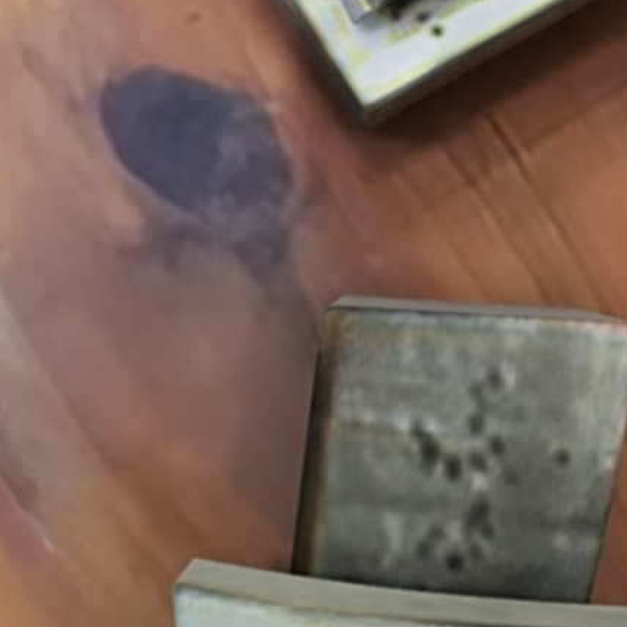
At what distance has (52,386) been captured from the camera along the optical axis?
16.1 cm

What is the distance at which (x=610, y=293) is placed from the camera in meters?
0.150

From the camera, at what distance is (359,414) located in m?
0.114

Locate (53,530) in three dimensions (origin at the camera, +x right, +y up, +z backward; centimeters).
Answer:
(-6.3, -5.2, -16.3)

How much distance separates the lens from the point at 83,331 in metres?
0.159

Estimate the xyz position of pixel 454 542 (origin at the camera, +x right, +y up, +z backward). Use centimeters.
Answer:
(2.3, -3.8, -11.5)

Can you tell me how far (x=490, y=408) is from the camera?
0.113m

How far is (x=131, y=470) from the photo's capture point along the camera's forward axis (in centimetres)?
16.0

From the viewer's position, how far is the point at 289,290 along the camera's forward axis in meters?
0.155

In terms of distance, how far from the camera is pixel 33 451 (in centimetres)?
16.2

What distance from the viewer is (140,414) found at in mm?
159

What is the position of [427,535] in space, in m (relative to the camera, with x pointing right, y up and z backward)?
(0.018, -0.037, -0.115)
